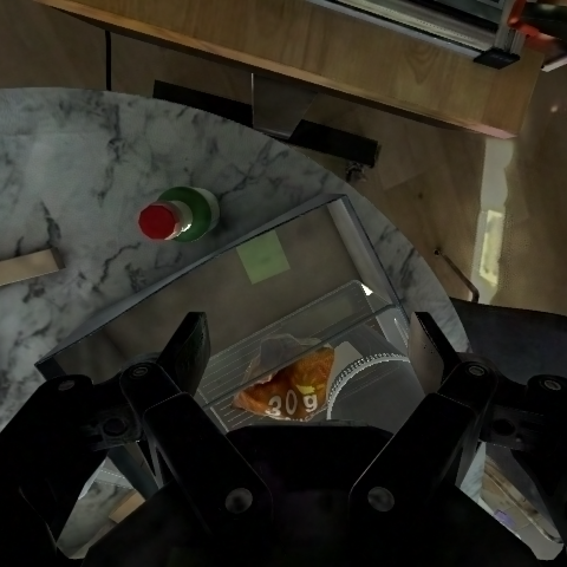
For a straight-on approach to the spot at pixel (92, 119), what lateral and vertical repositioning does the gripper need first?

8.8 inches to the left, 3.4 inches up

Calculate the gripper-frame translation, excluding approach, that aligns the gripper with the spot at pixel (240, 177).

3.0 inches to the left, 1.0 inches up

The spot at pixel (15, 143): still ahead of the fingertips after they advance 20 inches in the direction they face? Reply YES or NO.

NO

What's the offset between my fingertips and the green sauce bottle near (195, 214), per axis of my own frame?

3.7 inches to the left, 0.5 inches up, 6.0 inches forward

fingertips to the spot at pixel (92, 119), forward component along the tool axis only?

10.4 inches

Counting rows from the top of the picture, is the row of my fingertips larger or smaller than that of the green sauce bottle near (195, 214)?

larger

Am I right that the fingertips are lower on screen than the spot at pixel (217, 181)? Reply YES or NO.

YES

